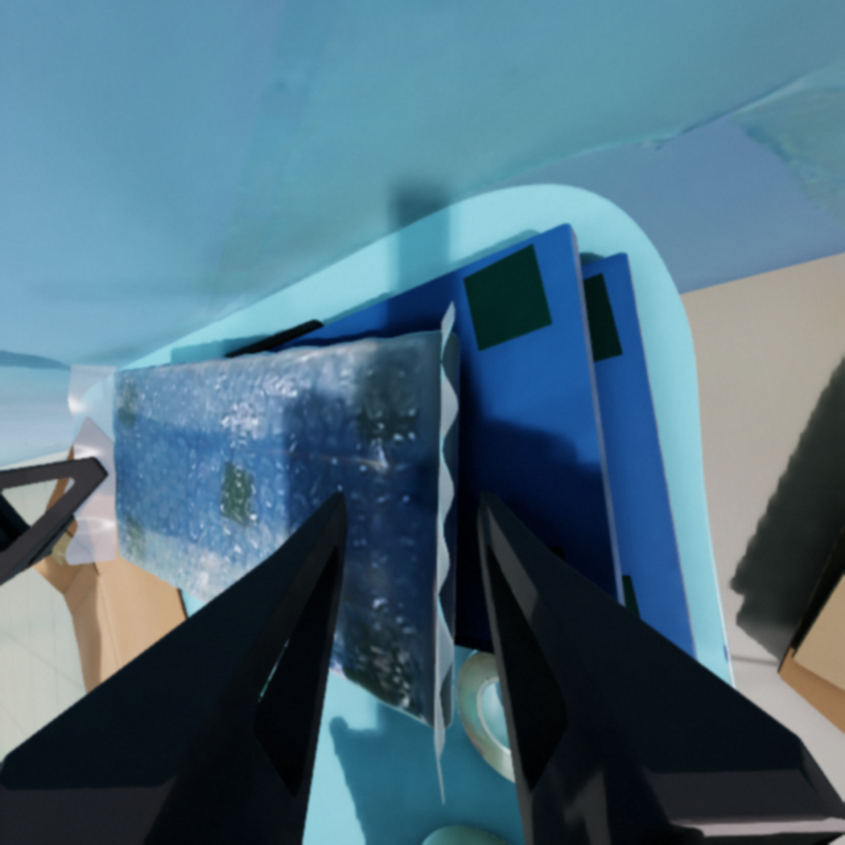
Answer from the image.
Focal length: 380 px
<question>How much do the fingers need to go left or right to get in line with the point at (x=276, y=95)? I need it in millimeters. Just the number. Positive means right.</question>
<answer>-39</answer>
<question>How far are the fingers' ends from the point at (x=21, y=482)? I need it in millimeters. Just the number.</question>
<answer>256</answer>
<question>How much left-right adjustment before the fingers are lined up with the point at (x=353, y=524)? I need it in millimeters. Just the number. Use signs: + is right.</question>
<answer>-21</answer>
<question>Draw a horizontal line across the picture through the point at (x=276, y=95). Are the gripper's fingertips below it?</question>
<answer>yes</answer>
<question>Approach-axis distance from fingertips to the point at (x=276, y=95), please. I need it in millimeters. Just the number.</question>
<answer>66</answer>
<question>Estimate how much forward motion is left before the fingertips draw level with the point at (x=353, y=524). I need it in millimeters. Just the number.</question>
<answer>10</answer>
